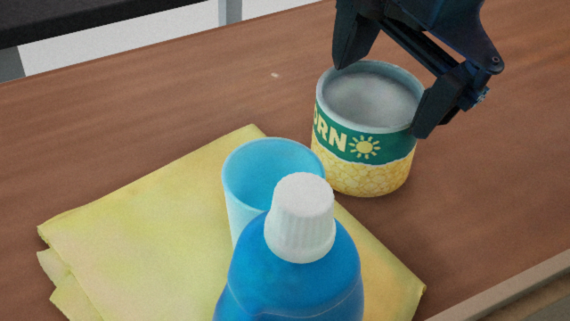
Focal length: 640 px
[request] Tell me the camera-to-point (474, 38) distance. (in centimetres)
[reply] 31.2
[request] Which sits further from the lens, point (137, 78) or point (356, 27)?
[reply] point (137, 78)
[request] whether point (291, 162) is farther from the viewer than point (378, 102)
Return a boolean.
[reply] false
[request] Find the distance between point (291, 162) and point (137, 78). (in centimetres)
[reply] 18.3
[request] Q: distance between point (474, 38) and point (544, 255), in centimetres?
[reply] 14.1
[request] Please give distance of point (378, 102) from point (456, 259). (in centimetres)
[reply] 10.1
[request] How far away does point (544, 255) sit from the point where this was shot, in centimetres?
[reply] 37.2
